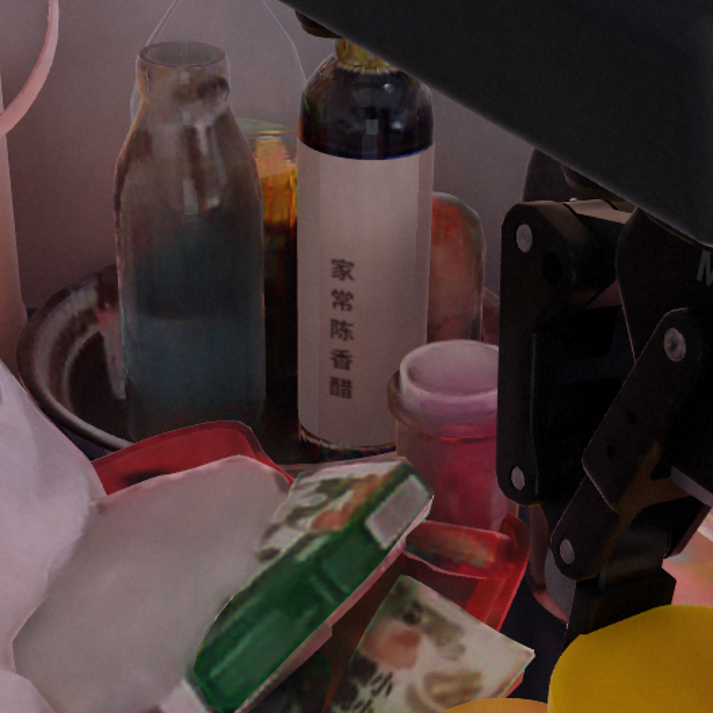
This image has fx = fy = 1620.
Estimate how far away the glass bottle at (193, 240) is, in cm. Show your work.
Real size ≈ 6.8 cm
Edges: (115, 243), (262, 239)
Size in the image = sqrt((262 - 115)^2 + (243 - 239)^2) = 147 px
Distance = focal length * real size / size in the image = 1620 * 6.8 / 147 = 74.9 cm
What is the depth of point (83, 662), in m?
0.518
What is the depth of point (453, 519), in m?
0.682
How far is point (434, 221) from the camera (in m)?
0.811
